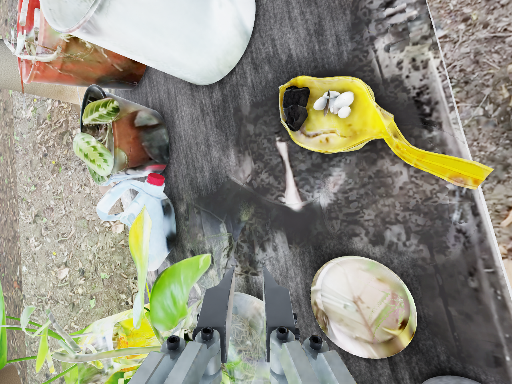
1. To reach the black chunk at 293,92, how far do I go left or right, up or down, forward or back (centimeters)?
Right: 5.1 centimetres, up: 10.8 centimetres, forward: 22.4 centimetres
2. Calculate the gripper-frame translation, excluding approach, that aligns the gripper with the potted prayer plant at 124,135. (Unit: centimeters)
Left: 20.7 centimetres, up: 4.3 centimetres
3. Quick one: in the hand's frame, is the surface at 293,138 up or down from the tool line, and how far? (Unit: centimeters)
Up: 5.4 centimetres
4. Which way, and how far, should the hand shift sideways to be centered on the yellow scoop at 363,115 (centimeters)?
Right: 12.6 centimetres
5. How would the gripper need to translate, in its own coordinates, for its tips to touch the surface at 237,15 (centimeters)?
Left: 2.0 centimetres, up: 20.5 centimetres, forward: 28.3 centimetres
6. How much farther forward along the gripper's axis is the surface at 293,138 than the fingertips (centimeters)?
~20.3 centimetres
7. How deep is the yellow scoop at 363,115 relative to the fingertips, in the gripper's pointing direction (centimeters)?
~18.1 centimetres
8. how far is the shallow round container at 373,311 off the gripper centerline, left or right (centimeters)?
Right: 13.8 centimetres
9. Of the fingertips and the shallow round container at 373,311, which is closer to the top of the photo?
The fingertips
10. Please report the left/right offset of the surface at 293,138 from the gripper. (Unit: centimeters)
Right: 5.1 centimetres
